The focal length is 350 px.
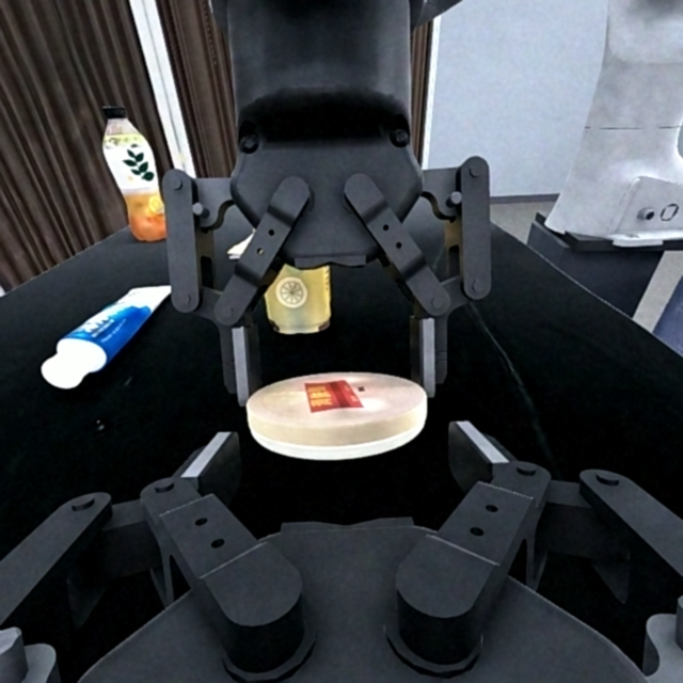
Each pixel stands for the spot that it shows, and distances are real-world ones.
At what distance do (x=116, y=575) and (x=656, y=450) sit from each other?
27.9 cm

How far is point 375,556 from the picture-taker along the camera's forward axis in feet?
0.232

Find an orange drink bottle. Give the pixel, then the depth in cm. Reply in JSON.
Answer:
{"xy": [151, 225], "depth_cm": 60.5}

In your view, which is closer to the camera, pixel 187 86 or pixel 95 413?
pixel 95 413

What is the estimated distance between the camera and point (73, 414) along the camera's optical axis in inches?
10.20

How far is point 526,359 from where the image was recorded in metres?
0.296

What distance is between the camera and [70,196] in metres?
0.856

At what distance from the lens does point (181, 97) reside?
0.903 meters

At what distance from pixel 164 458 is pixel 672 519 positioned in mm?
238

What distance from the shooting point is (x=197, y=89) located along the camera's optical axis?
0.929m

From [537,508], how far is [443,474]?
130 millimetres

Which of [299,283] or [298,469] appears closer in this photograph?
[298,469]

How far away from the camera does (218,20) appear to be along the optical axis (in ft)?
0.482

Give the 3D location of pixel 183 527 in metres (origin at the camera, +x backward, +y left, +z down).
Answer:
(-0.073, 0.033, 0.039)

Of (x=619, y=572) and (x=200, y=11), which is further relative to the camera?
(x=200, y=11)

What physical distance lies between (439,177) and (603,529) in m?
0.138

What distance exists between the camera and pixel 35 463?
0.731 ft

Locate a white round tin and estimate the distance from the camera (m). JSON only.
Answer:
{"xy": [323, 455], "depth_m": 0.123}

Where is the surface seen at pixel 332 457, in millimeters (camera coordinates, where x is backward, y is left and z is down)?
(-123, 3, 41)
